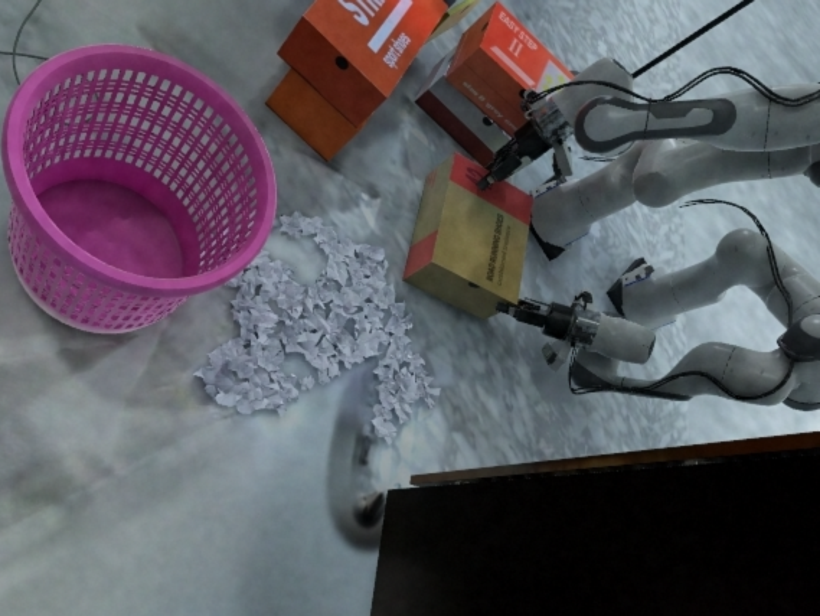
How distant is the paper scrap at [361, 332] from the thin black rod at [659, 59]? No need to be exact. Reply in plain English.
It's about 117 cm.
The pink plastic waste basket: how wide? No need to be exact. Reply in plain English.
I'd say 32 cm.
